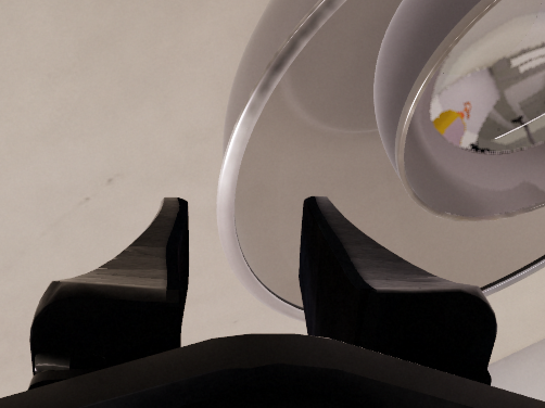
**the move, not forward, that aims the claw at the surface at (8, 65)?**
0.084 m to the left, then 0.018 m up

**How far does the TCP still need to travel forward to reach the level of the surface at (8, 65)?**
0.098 m

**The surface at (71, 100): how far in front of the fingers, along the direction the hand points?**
0.111 m

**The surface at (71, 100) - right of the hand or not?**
Nope

